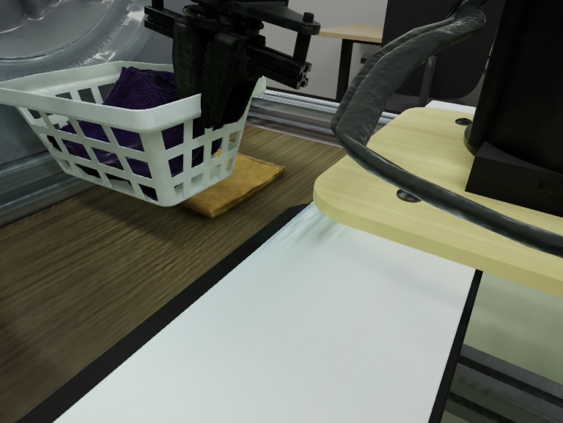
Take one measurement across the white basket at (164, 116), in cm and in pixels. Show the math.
True size: about 14.2 cm
Opposite edges: (24, 118), (239, 144)
Size in the image = sqrt((239 - 24)^2 + (144 - 118)^2) = 217 px
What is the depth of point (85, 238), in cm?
27.5
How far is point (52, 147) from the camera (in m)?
0.276
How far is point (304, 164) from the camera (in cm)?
39.8
